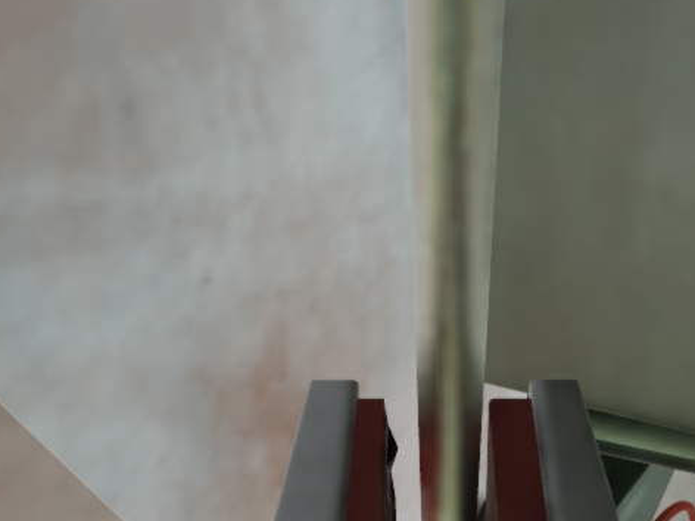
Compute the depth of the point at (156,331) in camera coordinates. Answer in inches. ~4.9 inches
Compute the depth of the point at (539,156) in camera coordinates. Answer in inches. ~5.6 inches
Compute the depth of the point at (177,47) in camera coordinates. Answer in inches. ~4.1 inches
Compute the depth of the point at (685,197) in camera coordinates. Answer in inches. ~5.5 inches
